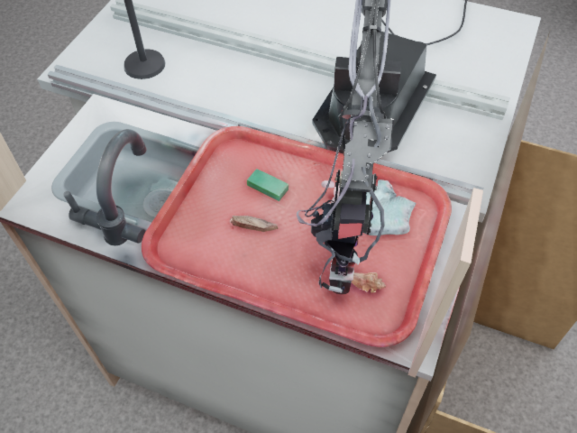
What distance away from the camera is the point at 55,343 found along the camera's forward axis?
1.654m

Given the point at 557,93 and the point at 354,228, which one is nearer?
the point at 354,228

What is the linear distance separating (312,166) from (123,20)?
1.842ft

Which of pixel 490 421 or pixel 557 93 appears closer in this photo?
pixel 490 421

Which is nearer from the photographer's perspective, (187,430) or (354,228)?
(354,228)

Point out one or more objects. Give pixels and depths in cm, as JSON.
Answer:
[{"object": "green block", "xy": [266, 187], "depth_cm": 97.9}, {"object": "shell", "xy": [366, 280], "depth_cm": 86.4}, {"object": "tap knob", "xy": [80, 212], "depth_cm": 94.7}]

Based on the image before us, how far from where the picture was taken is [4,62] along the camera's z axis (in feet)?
7.582

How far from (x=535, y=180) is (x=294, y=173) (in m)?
0.497

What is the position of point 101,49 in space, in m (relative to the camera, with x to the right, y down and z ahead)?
(-0.370, -0.331, 1.240)

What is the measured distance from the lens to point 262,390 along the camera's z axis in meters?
1.164

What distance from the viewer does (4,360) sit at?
162.8cm

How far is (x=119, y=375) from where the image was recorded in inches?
59.05

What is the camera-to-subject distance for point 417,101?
1.074m

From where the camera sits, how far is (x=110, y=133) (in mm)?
1087

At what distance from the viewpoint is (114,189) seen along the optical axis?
1.082 metres

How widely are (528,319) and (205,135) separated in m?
0.972

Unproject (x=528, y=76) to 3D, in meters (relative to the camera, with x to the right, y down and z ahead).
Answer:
(0.854, -0.498, 2.226)

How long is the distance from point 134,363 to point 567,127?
1573mm
